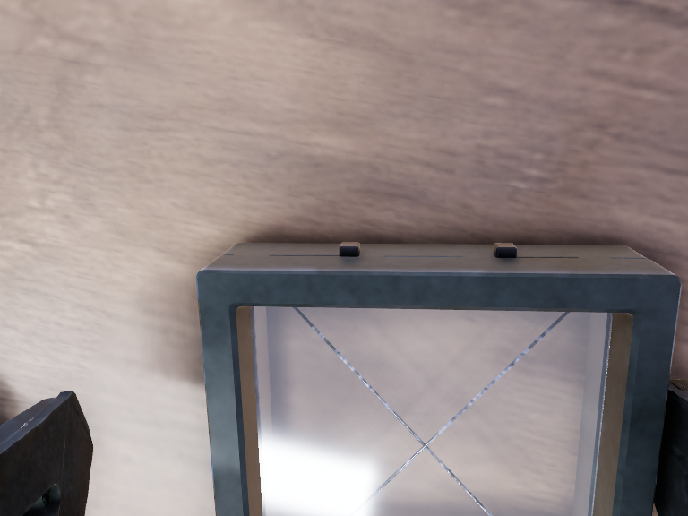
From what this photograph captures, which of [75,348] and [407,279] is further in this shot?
[75,348]

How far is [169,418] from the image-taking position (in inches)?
4.65

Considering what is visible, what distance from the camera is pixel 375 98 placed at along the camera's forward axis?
99mm

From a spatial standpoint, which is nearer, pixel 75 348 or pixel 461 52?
pixel 461 52

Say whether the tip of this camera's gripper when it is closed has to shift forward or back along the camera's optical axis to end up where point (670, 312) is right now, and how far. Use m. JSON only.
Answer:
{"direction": "back", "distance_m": 0.017}

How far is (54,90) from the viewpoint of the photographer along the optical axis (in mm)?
104

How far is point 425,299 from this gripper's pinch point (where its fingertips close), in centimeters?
2.7

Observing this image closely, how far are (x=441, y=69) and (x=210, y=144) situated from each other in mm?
42

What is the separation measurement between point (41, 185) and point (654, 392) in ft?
0.360

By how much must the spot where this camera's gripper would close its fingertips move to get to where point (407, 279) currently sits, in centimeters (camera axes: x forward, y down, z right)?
(-1.4, -2.4, 0.6)

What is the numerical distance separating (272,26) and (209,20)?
0.011 m

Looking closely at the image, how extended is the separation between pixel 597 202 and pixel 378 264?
0.041 metres

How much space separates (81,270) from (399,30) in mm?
74

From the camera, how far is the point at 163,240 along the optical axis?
0.109 meters

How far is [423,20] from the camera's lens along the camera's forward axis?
95 millimetres

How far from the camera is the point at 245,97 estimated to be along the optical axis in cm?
10.1

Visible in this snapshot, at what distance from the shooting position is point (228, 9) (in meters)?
0.098

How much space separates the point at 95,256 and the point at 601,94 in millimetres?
95

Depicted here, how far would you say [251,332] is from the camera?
9.8 centimetres

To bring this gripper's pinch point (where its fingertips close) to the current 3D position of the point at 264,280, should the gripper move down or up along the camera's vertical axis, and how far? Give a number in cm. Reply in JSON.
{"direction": "up", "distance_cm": 2.4}

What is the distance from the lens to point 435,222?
103 mm

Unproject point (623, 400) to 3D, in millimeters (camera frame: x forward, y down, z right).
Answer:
(87, 21, 42)

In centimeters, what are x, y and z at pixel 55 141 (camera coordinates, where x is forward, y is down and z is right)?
(10.6, -2.1, -5.3)

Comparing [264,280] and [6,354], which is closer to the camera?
[264,280]

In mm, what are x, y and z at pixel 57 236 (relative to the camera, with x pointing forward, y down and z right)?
(111, -4, -55)
